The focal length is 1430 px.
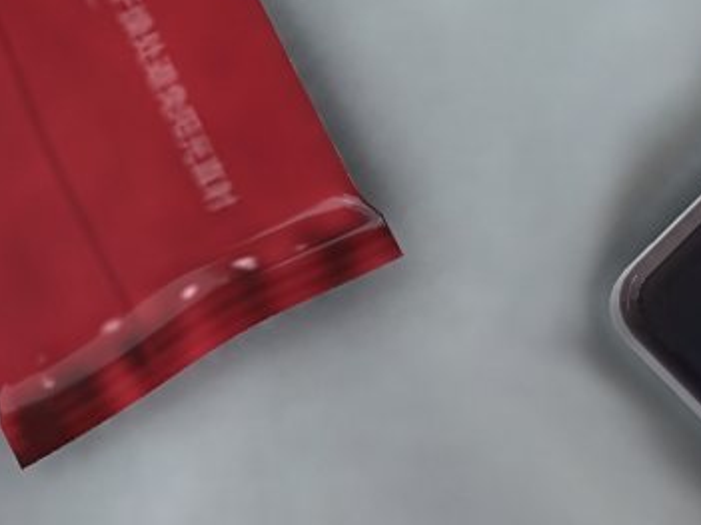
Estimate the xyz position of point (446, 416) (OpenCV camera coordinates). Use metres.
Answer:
(0.012, 0.019, 0.178)

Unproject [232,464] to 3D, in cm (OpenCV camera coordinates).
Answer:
(-1.4, 2.5, 17.8)

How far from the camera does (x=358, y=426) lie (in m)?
0.178

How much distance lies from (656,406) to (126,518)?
0.218ft

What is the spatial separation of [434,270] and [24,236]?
0.051m

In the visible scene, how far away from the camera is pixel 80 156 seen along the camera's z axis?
17.6 cm

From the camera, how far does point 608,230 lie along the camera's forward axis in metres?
0.181

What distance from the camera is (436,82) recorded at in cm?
18.4

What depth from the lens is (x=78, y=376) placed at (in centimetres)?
17.6

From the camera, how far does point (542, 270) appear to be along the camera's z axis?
0.180 m

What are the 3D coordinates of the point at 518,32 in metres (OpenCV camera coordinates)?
(0.022, -0.030, 0.184)

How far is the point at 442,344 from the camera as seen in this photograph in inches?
7.06

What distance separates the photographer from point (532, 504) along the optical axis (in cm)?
17.6

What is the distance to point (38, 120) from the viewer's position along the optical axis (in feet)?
0.577
